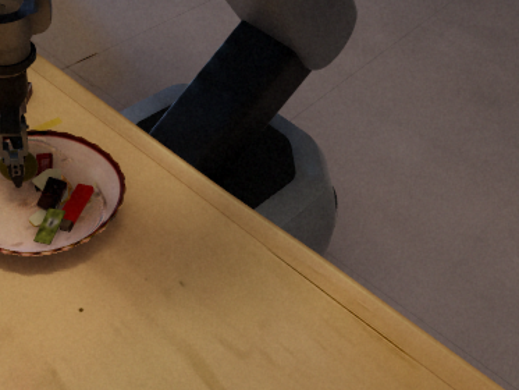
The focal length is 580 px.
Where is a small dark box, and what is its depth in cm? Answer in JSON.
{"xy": [54, 190], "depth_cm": 78.8}
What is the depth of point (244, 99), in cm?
102.4
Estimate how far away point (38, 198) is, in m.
0.811
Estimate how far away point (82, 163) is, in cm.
85.5
